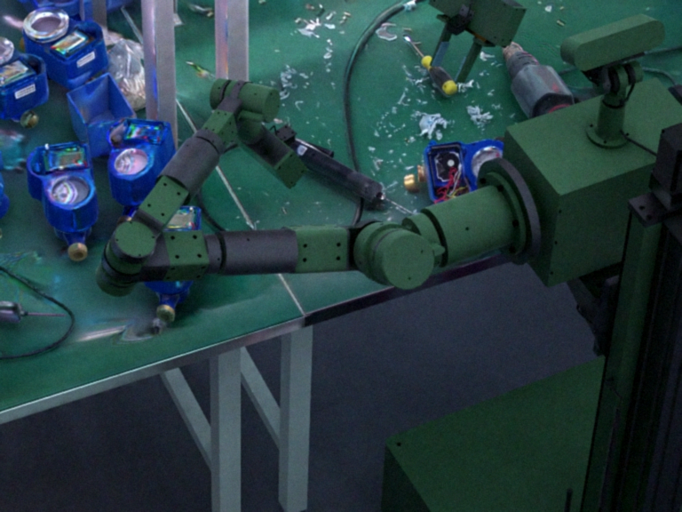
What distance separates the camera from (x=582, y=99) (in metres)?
4.053

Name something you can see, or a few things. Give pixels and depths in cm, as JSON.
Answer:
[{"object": "blue water meter", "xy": [70, 173], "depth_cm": 382.1}, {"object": "black electric screwdriver", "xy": [370, 188], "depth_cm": 391.1}]

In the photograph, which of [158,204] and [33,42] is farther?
[33,42]

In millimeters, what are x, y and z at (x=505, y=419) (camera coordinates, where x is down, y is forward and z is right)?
(289, 4232, 292)

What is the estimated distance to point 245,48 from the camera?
392.0cm

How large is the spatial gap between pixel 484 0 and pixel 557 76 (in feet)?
0.683

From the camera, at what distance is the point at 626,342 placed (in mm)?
3624

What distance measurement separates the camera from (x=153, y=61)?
3852mm

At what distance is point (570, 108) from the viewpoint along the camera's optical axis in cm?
364.3

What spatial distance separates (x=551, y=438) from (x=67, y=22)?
111.1 centimetres

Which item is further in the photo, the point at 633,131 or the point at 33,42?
the point at 33,42

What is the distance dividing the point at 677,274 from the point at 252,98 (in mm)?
682

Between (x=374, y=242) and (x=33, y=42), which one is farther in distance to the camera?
(x=33, y=42)

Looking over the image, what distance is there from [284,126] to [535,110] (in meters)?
0.473

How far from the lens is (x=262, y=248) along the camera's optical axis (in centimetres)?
349.5

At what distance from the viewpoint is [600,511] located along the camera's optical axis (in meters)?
3.840

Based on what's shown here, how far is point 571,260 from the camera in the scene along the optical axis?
11.933 ft

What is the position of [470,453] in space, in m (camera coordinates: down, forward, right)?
(0.345, 4.175, 0.226)
